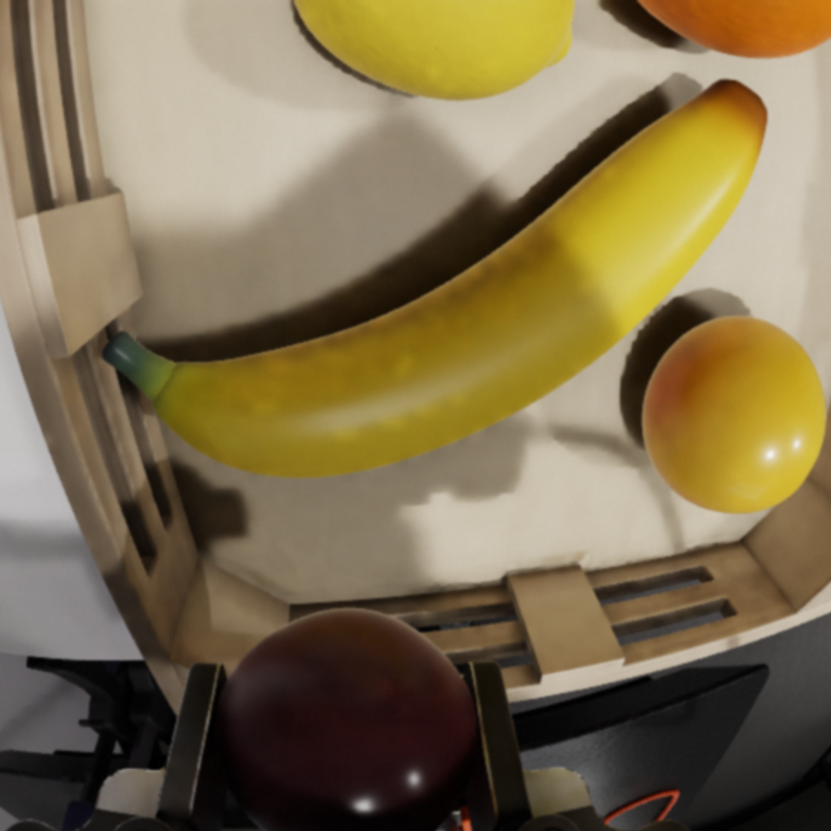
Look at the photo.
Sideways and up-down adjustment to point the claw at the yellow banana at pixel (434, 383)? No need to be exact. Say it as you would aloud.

Right by one inch, up by two inches.

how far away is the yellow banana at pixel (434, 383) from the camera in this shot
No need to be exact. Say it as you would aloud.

Five inches.

